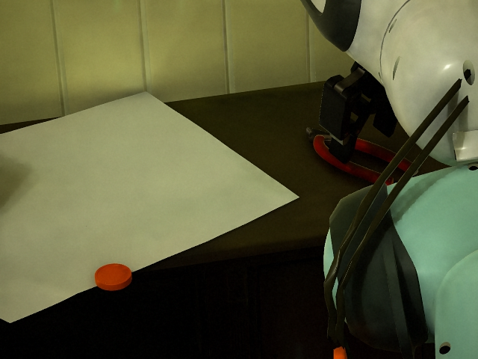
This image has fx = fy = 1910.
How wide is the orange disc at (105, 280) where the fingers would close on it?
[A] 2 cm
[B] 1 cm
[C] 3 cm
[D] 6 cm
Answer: C
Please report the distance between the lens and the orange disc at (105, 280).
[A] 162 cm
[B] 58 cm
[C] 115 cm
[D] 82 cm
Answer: A
